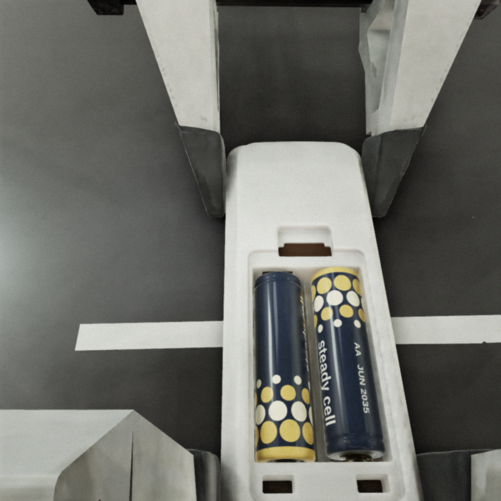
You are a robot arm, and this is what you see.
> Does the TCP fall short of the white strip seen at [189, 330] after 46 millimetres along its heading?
nope
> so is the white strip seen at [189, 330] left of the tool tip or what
yep
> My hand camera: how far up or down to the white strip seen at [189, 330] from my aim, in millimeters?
34 millimetres up
